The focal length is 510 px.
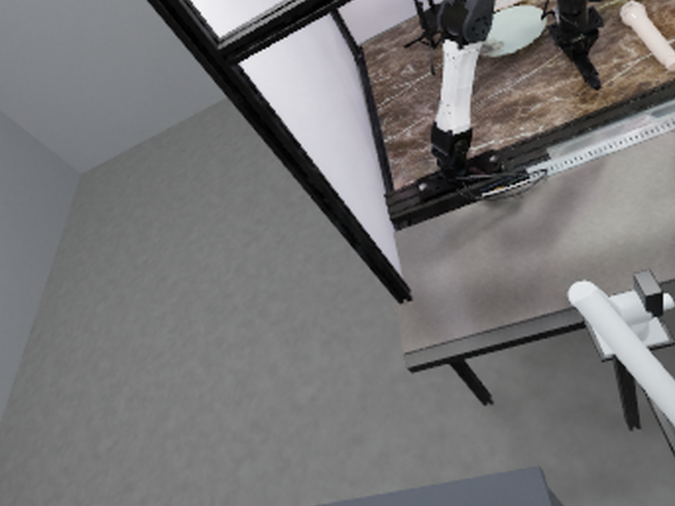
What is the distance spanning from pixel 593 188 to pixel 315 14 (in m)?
0.76

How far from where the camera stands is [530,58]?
1.37 meters

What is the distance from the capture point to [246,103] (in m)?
0.70

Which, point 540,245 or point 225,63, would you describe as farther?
point 540,245

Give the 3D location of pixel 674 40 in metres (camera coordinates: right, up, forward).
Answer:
(0.761, 0.487, 1.196)

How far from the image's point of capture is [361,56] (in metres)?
1.76

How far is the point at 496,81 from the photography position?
4.521ft

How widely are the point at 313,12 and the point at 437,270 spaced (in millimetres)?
696

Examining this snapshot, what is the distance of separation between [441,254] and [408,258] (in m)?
0.08

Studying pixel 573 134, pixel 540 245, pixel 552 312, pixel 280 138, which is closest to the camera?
pixel 280 138

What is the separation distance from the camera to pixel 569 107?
122.9 centimetres

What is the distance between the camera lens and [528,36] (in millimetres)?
1401

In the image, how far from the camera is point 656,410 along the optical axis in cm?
82.7

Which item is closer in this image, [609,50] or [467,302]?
[467,302]

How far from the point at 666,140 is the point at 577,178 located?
0.579 ft

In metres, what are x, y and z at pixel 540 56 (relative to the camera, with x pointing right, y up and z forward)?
(0.526, 0.519, 1.355)

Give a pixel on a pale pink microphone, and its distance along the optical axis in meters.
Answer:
(638, 18), 1.221 meters

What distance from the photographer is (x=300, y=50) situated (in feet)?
3.52
